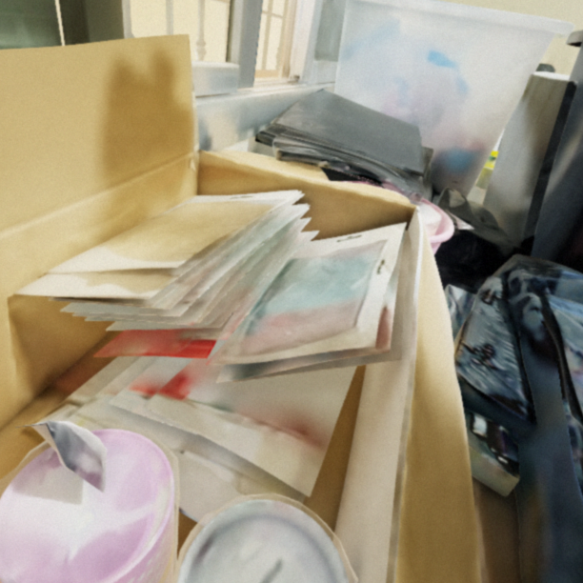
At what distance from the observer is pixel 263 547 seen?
0.569 feet

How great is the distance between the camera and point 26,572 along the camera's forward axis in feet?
0.475

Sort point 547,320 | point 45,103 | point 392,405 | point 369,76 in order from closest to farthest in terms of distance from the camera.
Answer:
point 392,405 → point 45,103 → point 547,320 → point 369,76

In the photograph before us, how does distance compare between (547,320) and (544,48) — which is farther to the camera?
(544,48)

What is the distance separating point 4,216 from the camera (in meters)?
0.258

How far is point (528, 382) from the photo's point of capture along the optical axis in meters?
0.370

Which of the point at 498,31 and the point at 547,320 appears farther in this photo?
the point at 498,31

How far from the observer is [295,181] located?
426 millimetres

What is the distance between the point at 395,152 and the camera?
0.591 m

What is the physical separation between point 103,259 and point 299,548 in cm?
23.5

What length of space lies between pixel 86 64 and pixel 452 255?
1.736 ft

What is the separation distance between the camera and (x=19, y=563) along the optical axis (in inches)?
5.77

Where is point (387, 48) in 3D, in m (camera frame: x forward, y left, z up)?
(0.739, -0.186, 0.475)

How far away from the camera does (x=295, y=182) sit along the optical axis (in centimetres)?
42.6

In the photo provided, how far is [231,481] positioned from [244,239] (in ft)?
0.590

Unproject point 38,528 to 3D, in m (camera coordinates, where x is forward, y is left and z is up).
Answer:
(0.157, 0.100, -0.093)

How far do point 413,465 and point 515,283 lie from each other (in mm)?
409
